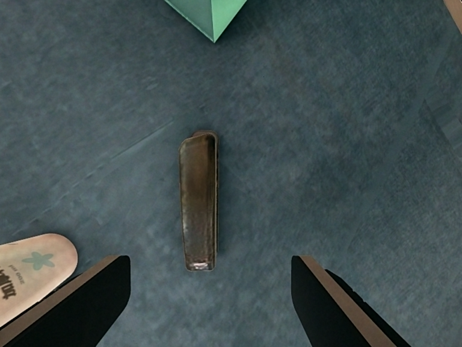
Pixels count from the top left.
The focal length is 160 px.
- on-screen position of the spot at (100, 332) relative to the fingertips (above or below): below
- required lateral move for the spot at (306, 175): right
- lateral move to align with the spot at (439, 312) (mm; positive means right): 248
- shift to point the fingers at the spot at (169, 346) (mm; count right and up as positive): [-56, -142]
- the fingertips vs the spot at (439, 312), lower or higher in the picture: higher
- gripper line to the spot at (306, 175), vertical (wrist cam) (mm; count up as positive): 39
